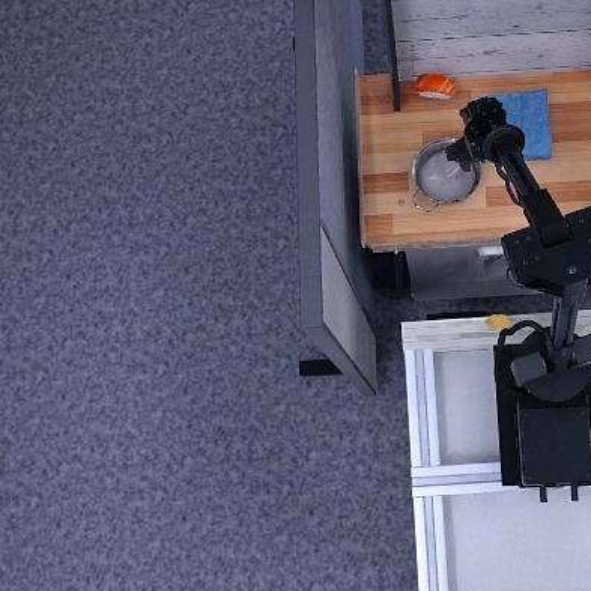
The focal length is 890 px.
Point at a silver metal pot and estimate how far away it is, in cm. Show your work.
Location: (448, 184)
Edge pixels: (412, 175), (480, 175)
Span in the image = 480 - 412 = 68 px
Physical span ≈ 10.0 cm
Distance = focal length · physical span / span in the image = 890 · 10.0 / 68 = 130.9 cm
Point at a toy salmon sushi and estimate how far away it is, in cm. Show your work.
Location: (430, 81)
Edge pixels: (415, 86), (456, 86)
Span in the image = 456 - 415 = 41 px
Physical span ≈ 6.1 cm
Distance = focal length · physical span / span in the image = 890 · 6.1 / 41 = 132.4 cm
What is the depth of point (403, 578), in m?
1.677
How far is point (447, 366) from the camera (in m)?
1.274
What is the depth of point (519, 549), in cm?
121.3
